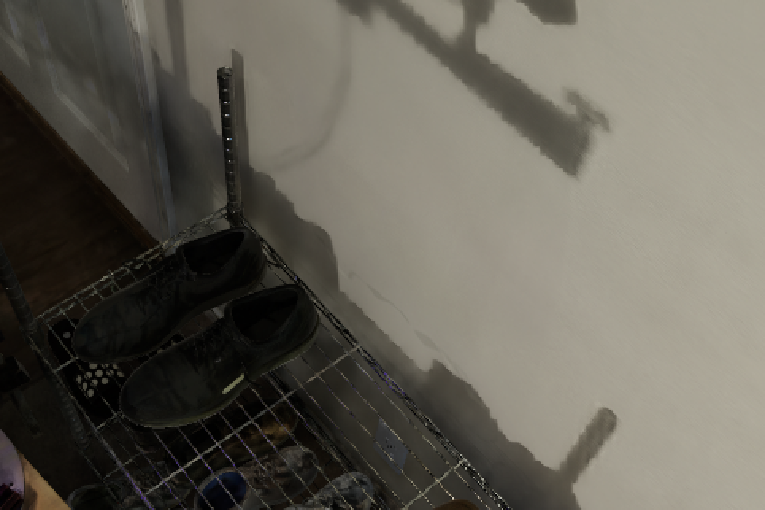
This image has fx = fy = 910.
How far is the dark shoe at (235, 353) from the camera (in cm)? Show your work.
Physical span ≈ 30.1 cm
Endpoints: (137, 424), (312, 298)
Span in pixels = √((312 − 137)² + (424 − 298)²) = 216 px
Depth = focal length × physical span / span in pixels = 910 × 30.1 / 216 = 126.8 cm
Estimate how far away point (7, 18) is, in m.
2.060
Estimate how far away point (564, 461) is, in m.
1.199
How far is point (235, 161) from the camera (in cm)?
140.1
